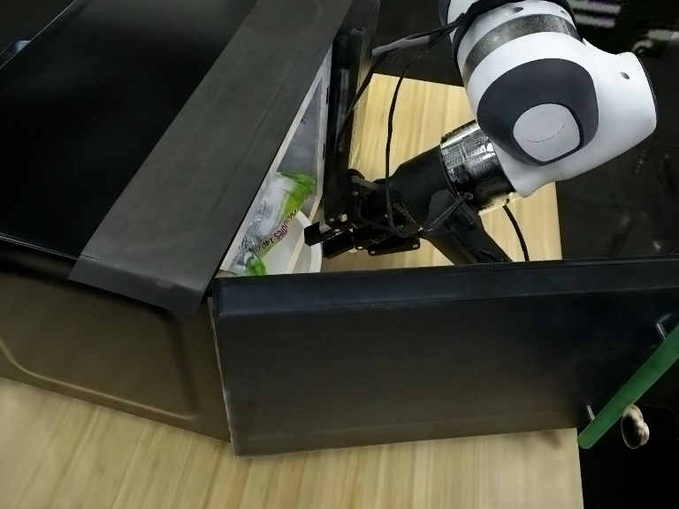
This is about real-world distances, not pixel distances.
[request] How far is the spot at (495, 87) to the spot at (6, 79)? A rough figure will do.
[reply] Roughly 0.41 metres.
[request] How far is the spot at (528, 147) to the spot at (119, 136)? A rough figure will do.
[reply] Roughly 0.33 metres.
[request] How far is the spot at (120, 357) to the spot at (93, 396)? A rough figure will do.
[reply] Roughly 0.12 metres.
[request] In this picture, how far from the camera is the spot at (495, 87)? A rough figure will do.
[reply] Roughly 0.46 metres.
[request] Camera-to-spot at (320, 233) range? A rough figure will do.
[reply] Roughly 0.67 metres.
